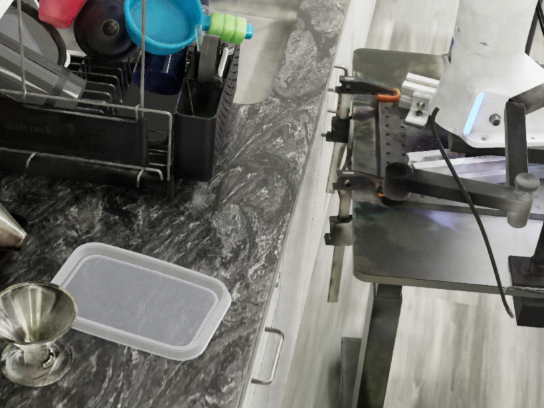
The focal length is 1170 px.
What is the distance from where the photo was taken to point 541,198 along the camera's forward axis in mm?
1809

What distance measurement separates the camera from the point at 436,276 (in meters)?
1.674

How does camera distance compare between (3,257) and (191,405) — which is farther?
(3,257)

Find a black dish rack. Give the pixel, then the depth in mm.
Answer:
(117, 151), 1632 mm

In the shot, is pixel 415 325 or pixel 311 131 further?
pixel 415 325

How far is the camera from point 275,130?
6.080ft

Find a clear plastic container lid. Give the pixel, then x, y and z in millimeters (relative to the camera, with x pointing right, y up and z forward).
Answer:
(111, 304), at (-211, -132, 1528)

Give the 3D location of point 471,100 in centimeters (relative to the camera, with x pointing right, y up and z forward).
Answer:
(30.0, 15.7, 176.4)

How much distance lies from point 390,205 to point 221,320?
0.391m

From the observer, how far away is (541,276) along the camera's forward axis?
65.98 inches

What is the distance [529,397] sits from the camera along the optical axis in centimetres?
262.0

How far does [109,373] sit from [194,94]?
17.48 inches

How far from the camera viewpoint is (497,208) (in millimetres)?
1225

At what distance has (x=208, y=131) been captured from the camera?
5.260 feet

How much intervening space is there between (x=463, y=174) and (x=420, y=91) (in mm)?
195

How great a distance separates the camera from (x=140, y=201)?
1.696 meters

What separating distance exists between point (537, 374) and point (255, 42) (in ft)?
3.349

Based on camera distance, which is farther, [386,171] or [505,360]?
[505,360]

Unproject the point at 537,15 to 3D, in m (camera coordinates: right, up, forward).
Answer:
(0.458, 0.326, 2.026)

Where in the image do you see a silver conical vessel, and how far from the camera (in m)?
[16,317], 1.423 m
